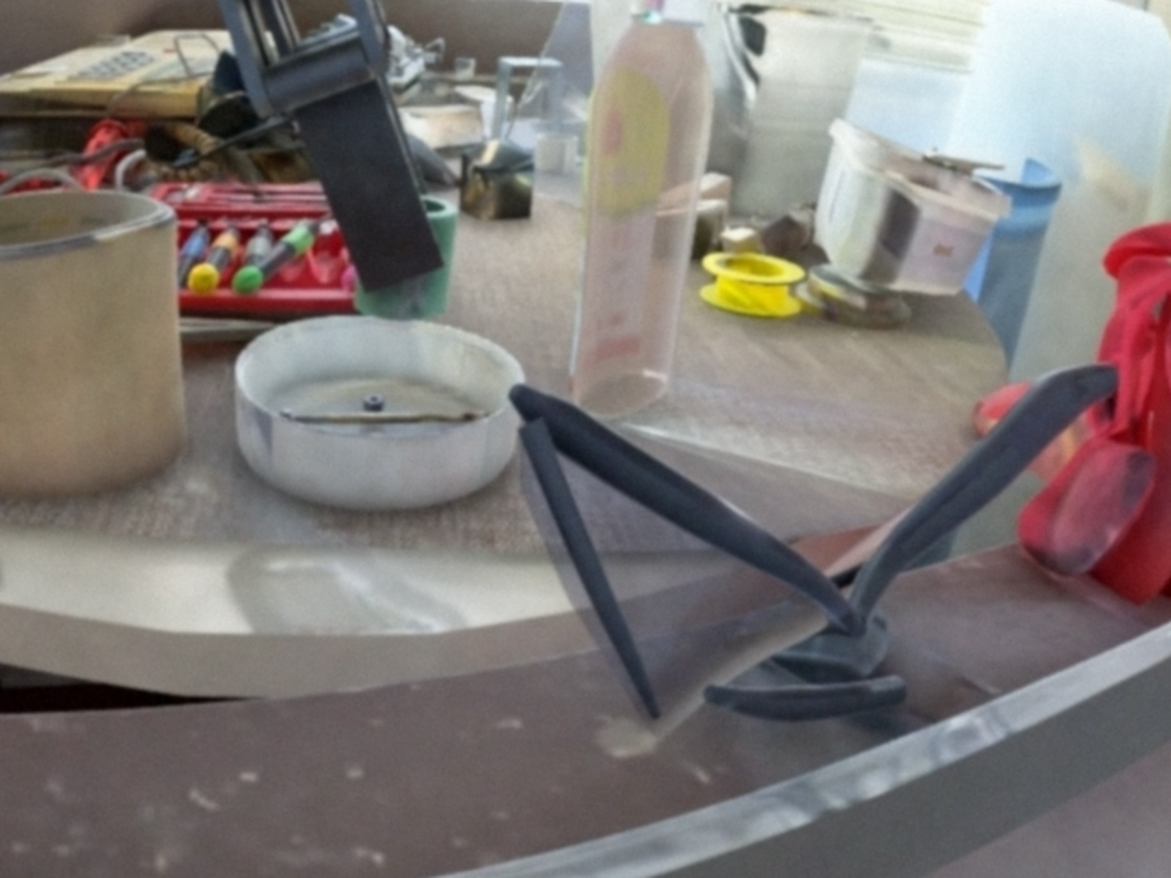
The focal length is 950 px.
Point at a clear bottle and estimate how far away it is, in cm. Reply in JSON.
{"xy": [669, 84], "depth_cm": 30.5}
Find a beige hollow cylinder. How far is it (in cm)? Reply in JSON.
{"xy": [50, 344], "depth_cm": 23.4}
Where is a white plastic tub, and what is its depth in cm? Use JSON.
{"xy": [933, 210], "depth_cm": 43.8}
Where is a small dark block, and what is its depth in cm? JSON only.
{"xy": [504, 193], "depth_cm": 59.4}
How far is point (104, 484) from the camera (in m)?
0.26
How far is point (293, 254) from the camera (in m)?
0.42
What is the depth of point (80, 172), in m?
0.56
